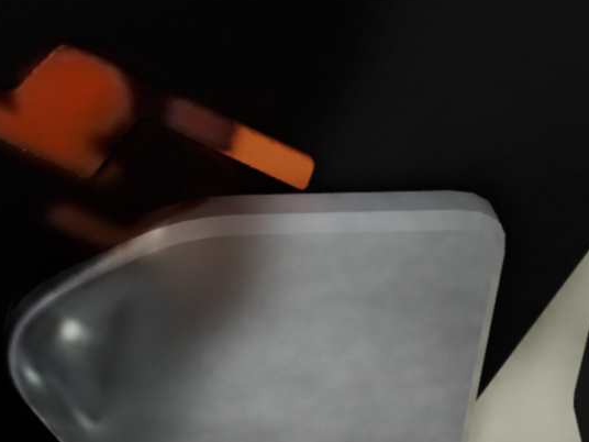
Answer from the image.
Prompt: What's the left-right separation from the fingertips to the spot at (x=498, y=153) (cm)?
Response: right by 2.5cm

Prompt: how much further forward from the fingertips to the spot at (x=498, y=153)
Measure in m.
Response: 0.005m

